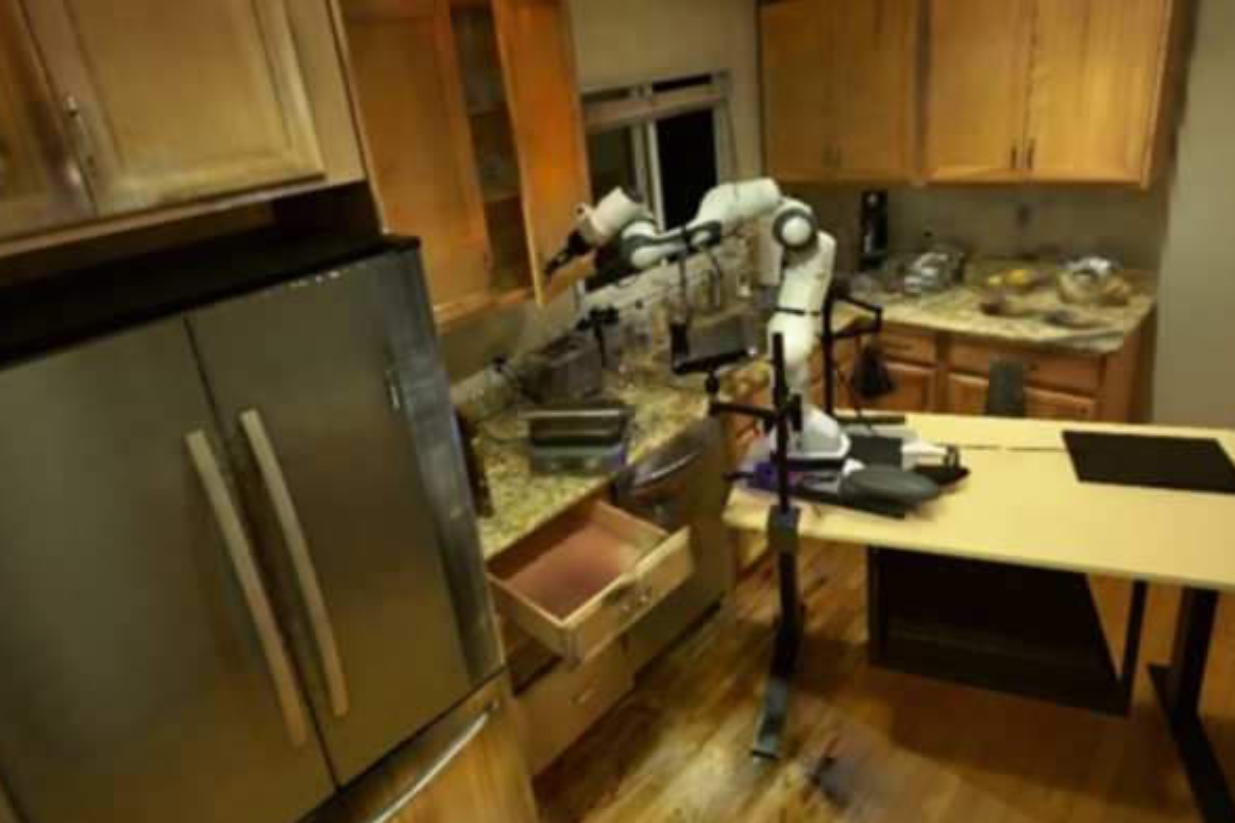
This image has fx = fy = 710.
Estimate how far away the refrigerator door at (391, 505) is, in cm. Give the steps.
Real span ≈ 44.9 cm
Opposite edges: (258, 549), (468, 480)
Span in the image = √((468 - 258)² + (549 - 480)²) = 221 px
Depth = focal length · real span / span in the image = 710 · 44.9 / 221 = 144.2 cm
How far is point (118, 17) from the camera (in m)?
1.16
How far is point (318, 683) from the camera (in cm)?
140.9
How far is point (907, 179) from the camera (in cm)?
300.9
